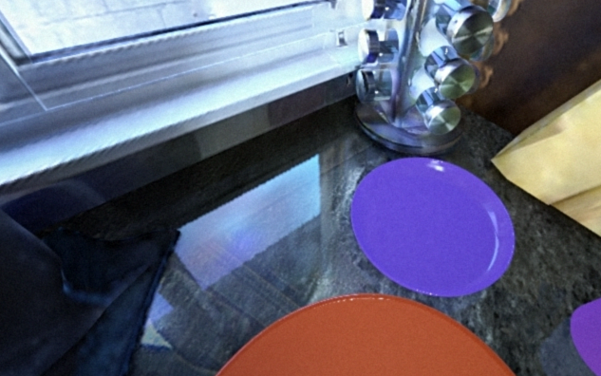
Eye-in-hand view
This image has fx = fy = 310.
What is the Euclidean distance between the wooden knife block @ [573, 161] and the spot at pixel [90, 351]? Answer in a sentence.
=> It comes to 491 millimetres.
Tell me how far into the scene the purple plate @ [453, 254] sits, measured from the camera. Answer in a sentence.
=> That's 310 millimetres.
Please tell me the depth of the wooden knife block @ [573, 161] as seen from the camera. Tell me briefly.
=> Maybe 279 millimetres.
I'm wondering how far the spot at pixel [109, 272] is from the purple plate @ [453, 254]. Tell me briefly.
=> Estimated: 332 millimetres.
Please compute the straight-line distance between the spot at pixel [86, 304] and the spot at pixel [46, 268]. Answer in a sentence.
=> It's about 59 millimetres.
